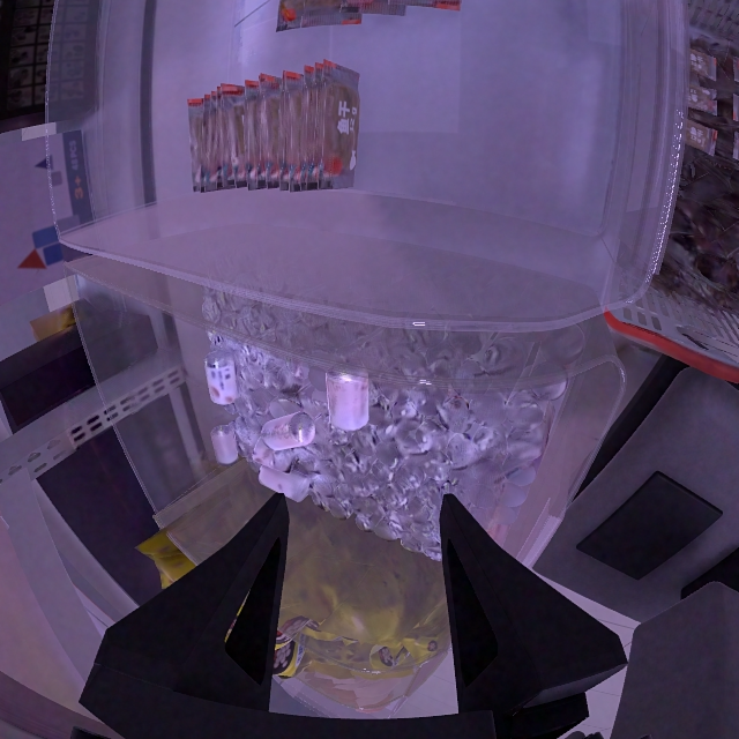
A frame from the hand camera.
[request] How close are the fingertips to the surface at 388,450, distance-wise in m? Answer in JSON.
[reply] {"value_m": 0.115}
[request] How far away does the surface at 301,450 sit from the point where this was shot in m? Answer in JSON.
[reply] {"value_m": 0.287}
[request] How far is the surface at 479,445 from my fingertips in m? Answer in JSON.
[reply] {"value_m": 0.099}
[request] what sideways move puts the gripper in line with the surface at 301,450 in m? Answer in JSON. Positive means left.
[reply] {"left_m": 0.052}
